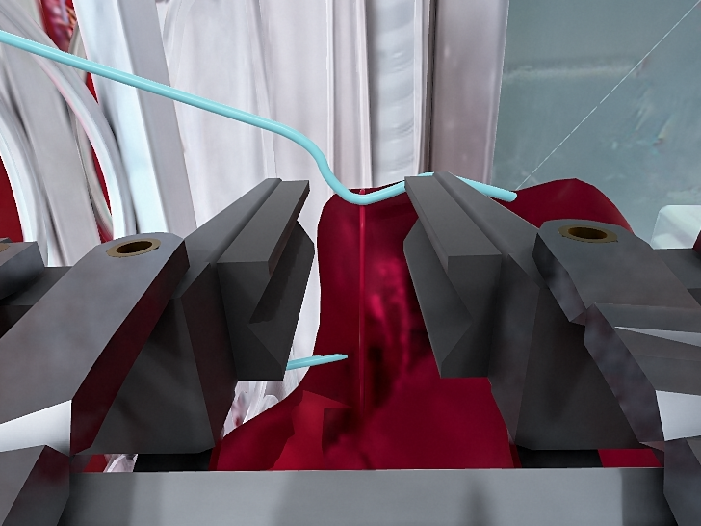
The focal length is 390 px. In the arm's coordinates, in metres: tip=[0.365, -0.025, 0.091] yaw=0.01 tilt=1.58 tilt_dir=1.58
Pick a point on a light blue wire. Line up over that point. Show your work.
Light blue wire: at (329, 178)
Where the gripper would land: (360, 331)
Gap right in the image ≈ -0.008 m
Gap up in the image ≈ 0.011 m
Image right, in the arm's axes = (cos(yaw), sin(yaw)) = (cos(0.01), sin(0.01)) = (1.000, 0.010)
Image up, in the arm's axes = (-sin(yaw), cos(yaw)) = (-0.010, 1.000)
Move = gap right × image right + gap up × image up = -0.008 × (1.000, 0.010) + 0.011 × (-0.010, 1.000) = (-0.008, 0.011) m
Goal = tip + move = (0.365, -0.025) + (-0.008, 0.011) = (0.357, -0.014) m
Distance to move = √((-0.008)² + 0.011²) = 0.014 m
Lined up before the move (within 0.02 m)? 0.014 < 0.02, so yes
